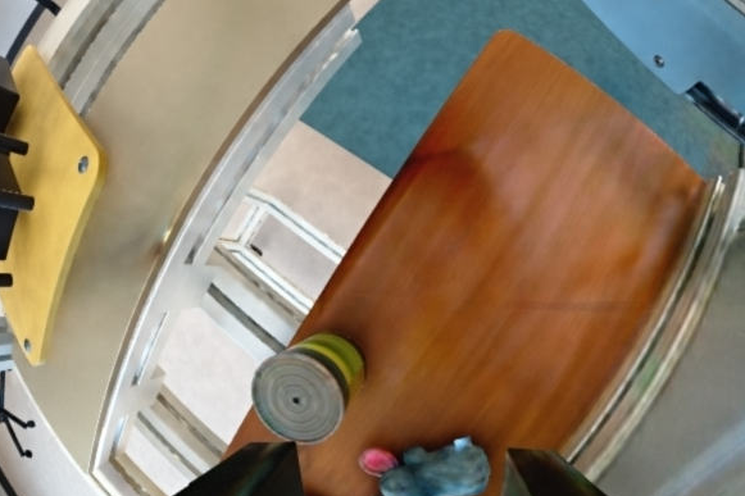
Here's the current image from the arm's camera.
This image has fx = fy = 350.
1. Along the gripper's pointing direction, would the can lie beyond a 1 inch advance? True or false?
True
2. what sideways move puts the gripper in line with the can? Report lengths in inches. Number only. Count right as positive.
-1.9
3. Work out how the tool tip must move in its own frame to touch the spot at pixel x=51, y=158. Report lengths in inches. Number only. Positive means right and down and forward.
(-7.8, -4.1, 1.7)
4. Move the end effector until it points at the spot at pixel x=455, y=224 — how far in each direction, sideways and vertical? Report lengths in inches. Number only. Use signs: + is right and down.
(1.0, -2.7)
5. In the wrist view, how should the gripper be shifted to sit in line with the spot at pixel x=395, y=296? Report lengths in inches. Number only. Positive means right and down.
(-0.3, -1.2)
6. Tell me how far into the scene the spot at pixel x=395, y=296 sits, measured from the camera. Report lengths in inches. Number only.
7.6
